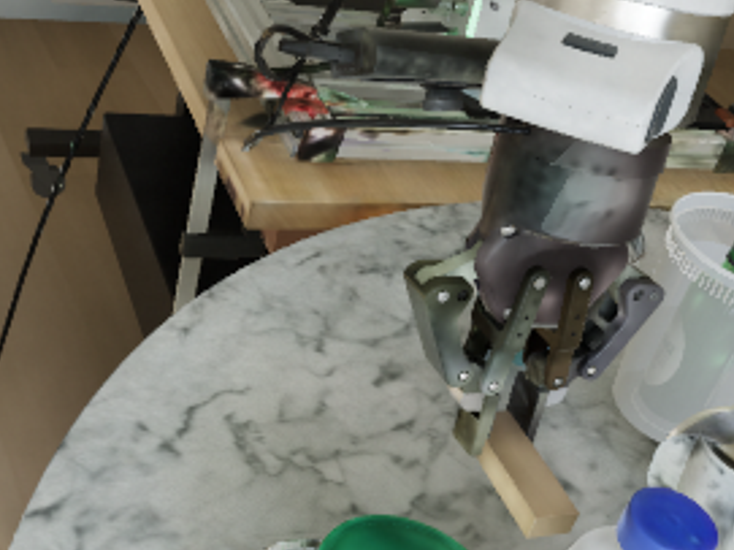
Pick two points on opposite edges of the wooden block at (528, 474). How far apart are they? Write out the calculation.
Actual size ≈ 2.9 cm
Opposite edges: (498, 495), (546, 463)
Size in the image = sqrt((546 - 498)^2 + (495 - 463)^2) = 58 px
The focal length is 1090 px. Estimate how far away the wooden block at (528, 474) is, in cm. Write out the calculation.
Depth = focal length * actual size / size in the image = 1090 * 2.9 / 58 = 54.5 cm
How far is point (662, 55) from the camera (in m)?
0.412
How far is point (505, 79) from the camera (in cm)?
39.9
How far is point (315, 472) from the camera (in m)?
0.618
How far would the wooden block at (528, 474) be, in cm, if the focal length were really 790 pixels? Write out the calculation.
Depth = focal length * actual size / size in the image = 790 * 2.9 / 58 = 39.5 cm
